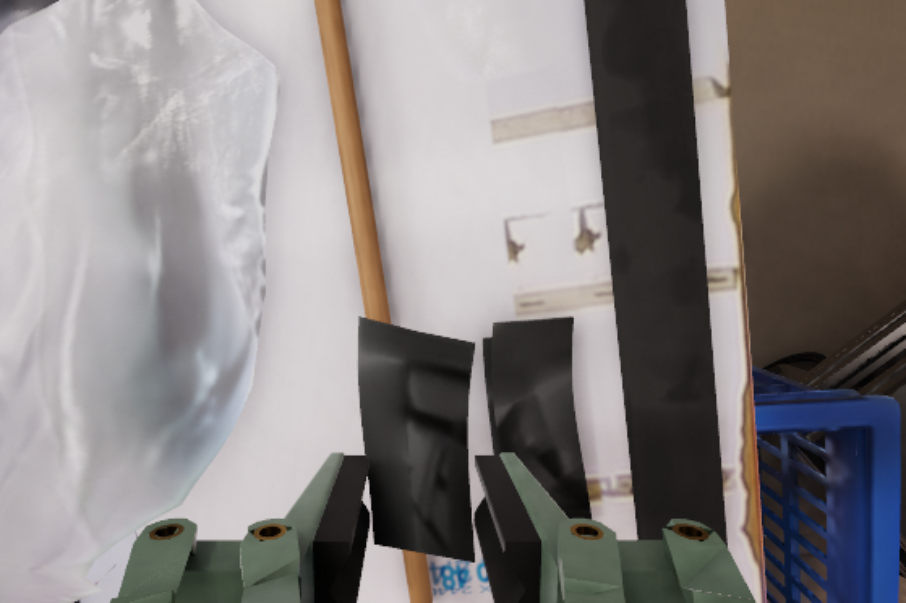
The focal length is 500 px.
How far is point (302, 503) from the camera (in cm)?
11.7
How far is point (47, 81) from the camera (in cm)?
20.4
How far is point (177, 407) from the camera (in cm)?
20.8
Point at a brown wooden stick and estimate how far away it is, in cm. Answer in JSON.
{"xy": [358, 166], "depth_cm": 20.7}
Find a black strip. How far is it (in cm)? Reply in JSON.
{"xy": [647, 185], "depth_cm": 20.1}
